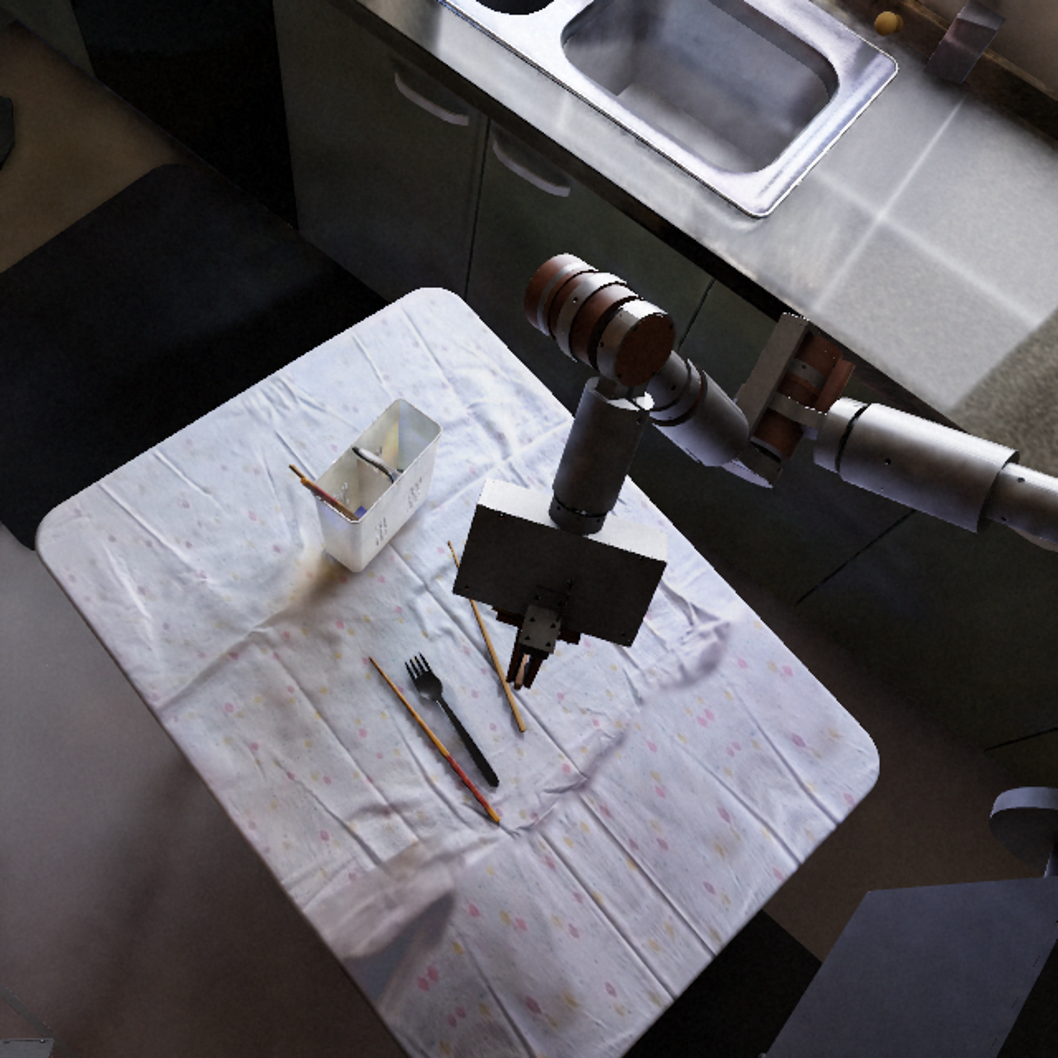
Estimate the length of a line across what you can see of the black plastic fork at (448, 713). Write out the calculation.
Actual span ≈ 17.1 cm
Endpoints: (410, 659), (499, 783)
Apparent span = √((499 − 410)² + (783 − 659)²) = 153 px
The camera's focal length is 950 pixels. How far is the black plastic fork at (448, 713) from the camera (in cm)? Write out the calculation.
Depth = focal length × actual span ÷ apparent span = 950 × 17.1 ÷ 153 = 106.2 cm
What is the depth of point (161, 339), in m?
2.030
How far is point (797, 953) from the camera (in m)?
1.367
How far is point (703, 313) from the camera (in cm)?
140.7
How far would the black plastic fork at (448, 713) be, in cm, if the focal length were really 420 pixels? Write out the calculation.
Depth = focal length × actual span ÷ apparent span = 420 × 17.1 ÷ 153 = 46.9 cm
